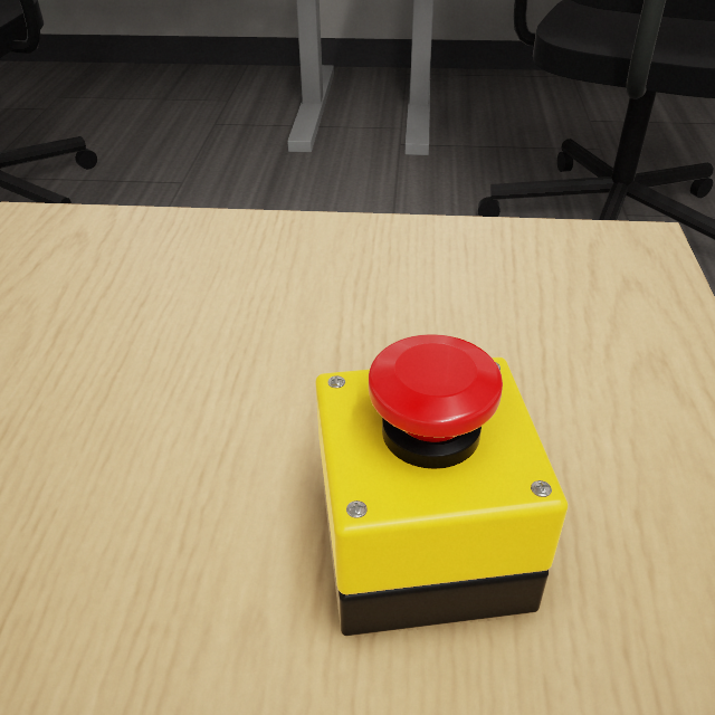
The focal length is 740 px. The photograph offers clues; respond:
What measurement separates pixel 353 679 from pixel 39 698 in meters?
0.10

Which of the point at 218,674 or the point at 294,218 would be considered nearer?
the point at 218,674

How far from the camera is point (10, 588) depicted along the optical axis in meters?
0.26

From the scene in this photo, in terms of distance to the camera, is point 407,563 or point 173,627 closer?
point 407,563

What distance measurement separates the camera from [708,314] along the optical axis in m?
0.37

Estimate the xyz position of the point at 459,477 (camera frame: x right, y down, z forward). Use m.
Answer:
(0.030, 0.035, 0.218)

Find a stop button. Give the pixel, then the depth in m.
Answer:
[447, 459], 0.218 m

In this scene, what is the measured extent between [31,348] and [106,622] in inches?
6.41

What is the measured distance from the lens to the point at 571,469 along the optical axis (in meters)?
0.29

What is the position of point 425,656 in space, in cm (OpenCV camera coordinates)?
(2.2, 9.6, 23.7)

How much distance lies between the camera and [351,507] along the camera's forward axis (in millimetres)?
209

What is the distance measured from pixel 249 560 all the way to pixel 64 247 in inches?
9.82

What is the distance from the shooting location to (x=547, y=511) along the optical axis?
0.21 meters

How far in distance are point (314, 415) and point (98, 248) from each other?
0.19 meters

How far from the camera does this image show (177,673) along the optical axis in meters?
0.23

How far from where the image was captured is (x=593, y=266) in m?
0.41

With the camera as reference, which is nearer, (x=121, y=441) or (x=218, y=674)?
(x=218, y=674)

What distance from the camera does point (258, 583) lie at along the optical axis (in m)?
0.26
